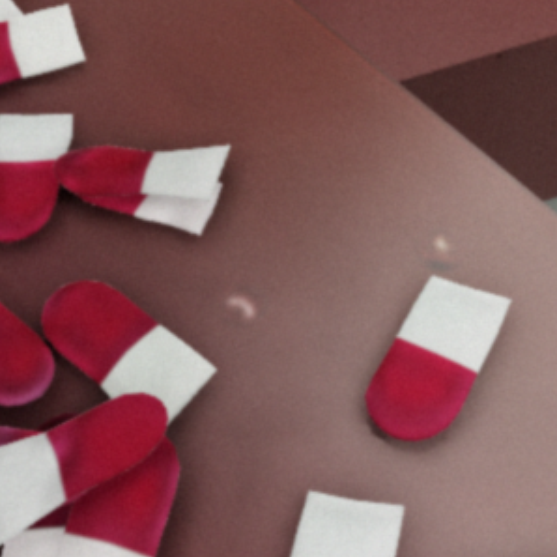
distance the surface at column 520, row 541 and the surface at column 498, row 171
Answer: 0.112 meters.
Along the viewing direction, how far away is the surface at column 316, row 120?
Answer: 0.313 meters.
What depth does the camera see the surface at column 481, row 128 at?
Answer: 0.989 meters.
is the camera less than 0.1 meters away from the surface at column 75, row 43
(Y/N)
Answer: N.
